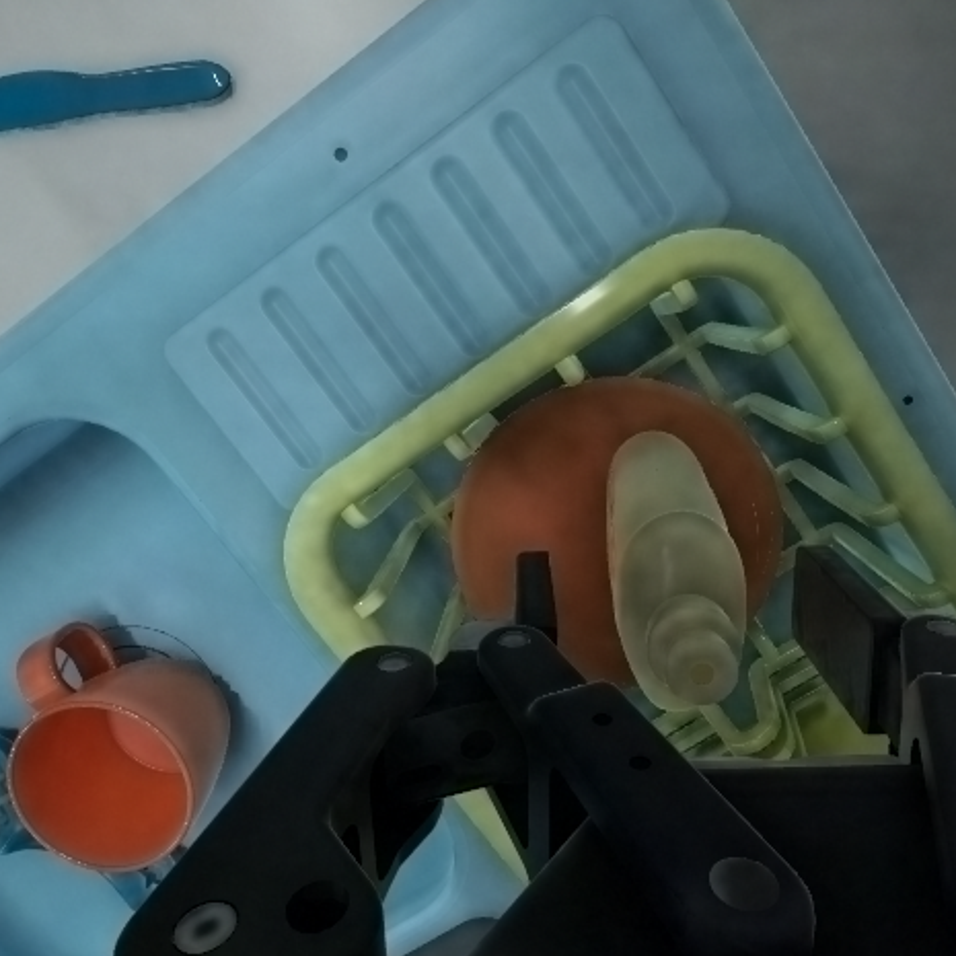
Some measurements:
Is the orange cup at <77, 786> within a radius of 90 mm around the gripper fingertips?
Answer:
No.
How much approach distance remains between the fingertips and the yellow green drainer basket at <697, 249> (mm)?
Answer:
Approximately 12 mm.
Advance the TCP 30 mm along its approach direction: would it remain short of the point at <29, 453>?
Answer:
Yes.
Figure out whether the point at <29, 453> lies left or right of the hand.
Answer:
Left.
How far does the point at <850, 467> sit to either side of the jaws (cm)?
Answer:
Right by 6.3 cm.
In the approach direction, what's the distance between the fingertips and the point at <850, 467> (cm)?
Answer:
Approximately 5.9 cm.
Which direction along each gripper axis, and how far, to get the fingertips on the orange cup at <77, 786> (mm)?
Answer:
Left by 179 mm, down by 101 mm, forward by 60 mm.
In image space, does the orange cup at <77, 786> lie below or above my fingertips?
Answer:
Below.
